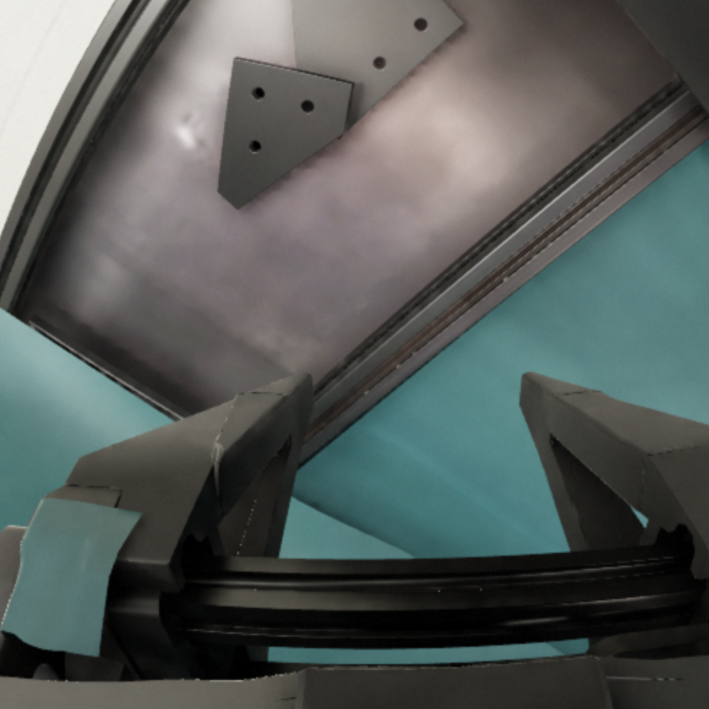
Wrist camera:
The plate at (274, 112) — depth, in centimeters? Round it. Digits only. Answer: 22
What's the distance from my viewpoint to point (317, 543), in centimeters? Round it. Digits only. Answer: 34
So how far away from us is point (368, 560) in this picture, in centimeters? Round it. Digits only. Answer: 9
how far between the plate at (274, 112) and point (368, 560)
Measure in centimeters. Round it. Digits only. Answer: 18
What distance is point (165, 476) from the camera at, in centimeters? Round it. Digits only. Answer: 9
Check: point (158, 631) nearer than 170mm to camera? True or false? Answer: true
